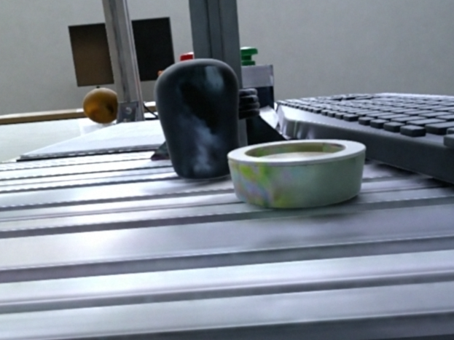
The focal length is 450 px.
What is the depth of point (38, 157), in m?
0.351
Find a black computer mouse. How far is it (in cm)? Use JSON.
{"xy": [203, 127], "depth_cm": 21.5}
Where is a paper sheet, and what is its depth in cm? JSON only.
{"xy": [127, 131], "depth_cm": 49.8}
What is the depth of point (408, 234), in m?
0.126
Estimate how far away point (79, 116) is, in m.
2.242
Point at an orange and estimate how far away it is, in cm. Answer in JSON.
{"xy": [95, 106], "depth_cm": 68.6}
